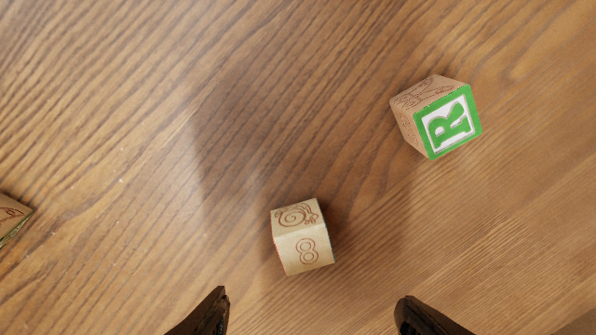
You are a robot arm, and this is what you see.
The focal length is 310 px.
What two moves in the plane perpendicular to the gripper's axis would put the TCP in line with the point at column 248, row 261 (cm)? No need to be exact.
The gripper should go 4cm left and 3cm down.

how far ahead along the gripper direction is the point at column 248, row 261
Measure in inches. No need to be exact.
3in.

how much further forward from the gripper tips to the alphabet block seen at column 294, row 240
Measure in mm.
Still 36mm.

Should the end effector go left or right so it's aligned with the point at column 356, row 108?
Hmm, right.

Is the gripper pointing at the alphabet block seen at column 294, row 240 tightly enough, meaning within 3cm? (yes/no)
Yes.

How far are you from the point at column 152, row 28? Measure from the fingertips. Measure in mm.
Distance is 147mm.

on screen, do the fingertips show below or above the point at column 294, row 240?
In the photo, the fingertips are below the point at column 294, row 240.

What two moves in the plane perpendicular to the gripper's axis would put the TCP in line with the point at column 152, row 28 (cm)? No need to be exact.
The gripper should go 7cm left and 12cm up.

